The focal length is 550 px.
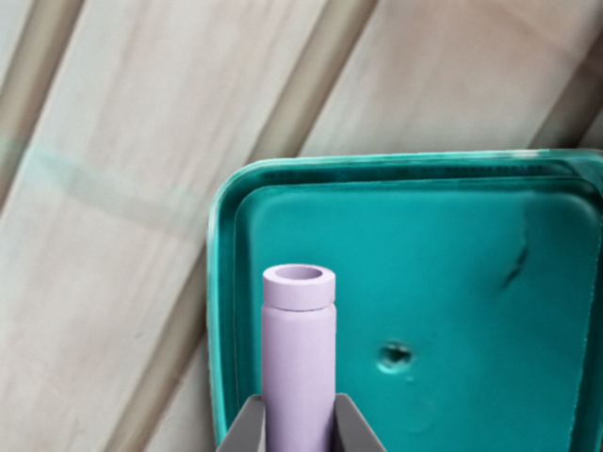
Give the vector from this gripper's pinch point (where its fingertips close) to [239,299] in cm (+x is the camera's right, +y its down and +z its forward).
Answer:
(-1.4, -2.1, 2.0)

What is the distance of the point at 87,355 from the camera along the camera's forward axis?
5.60 inches

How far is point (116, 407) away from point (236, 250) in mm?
59

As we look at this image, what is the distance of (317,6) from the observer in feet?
0.395

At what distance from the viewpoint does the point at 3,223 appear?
13.3 centimetres

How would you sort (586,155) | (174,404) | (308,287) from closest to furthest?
1. (308,287)
2. (586,155)
3. (174,404)

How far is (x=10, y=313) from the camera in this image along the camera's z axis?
13.9cm

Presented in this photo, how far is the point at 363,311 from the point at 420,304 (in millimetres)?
14

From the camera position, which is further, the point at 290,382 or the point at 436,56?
the point at 436,56

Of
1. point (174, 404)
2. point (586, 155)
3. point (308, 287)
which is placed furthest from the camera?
point (174, 404)

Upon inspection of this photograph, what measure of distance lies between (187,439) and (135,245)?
5.6cm

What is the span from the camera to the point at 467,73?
124 mm

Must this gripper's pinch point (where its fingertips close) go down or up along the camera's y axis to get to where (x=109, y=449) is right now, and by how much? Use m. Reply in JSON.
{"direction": "down", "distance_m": 0.023}

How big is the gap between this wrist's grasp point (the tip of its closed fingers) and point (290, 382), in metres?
0.017

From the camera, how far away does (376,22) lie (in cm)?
12.1

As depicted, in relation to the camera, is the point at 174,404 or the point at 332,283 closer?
the point at 332,283

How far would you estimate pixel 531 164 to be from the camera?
12.7 cm

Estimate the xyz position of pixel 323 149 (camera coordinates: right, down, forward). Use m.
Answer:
(0.005, -0.018, 0.129)

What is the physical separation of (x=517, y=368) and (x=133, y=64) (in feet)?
0.377

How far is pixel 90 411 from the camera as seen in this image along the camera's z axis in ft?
0.481

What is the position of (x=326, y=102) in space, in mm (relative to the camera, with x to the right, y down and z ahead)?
(6, -28, 126)

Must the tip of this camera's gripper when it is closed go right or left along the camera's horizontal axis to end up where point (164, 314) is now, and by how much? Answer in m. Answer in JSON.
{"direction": "left", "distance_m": 0.034}

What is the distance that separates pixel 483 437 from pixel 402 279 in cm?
4.7

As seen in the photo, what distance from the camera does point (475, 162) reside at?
0.127 m

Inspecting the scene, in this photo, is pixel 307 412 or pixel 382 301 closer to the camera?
pixel 307 412

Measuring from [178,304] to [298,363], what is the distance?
5.3 cm

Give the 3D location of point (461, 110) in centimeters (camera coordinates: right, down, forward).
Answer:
(3.7, -2.7, 12.6)
